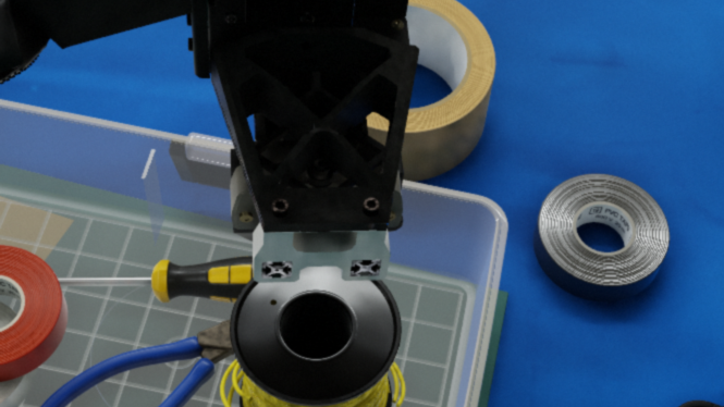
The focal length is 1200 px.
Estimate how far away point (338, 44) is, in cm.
39.4
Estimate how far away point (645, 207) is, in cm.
69.7
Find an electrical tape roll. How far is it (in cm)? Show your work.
Location: (633, 224)
Edges: (541, 207), (659, 267)
Span in the image = √((659 − 541)² + (267 − 207)²) = 132 px
True span ≈ 7.5 cm
Depth = focal length × true span / span in the image = 1200 × 7.5 / 132 = 68.2 cm
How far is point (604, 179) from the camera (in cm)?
70.4
